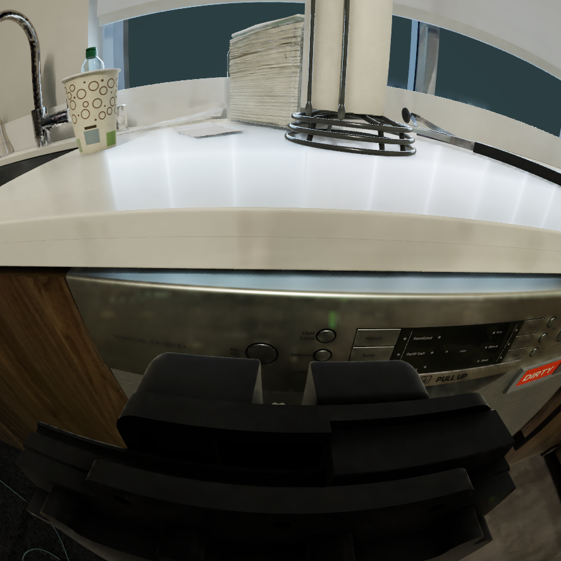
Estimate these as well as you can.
Relative to the camera, the wire paper towel holder seen at x=305, y=118 sits at a depth of thirty centimetres.
Relative to the camera, the patterned paper cup seen at x=92, y=129 sits at a depth of thirty-one centimetres.
Relative to the camera, pixel x=250, y=139 sits at a depth of thirty-four centimetres.
Relative to the camera, the clear soap bottle seen at x=2, y=139 sits at a depth of fifty-five centimetres.
Relative to the camera, pixel x=123, y=258 sits at a depth of seventeen centimetres.
Relative to the camera, the paper napkin seen at x=213, y=128 sits at a depth of forty-four centimetres.
The distance from the camera to pixel x=378, y=214 comes out to fifteen centimetres.
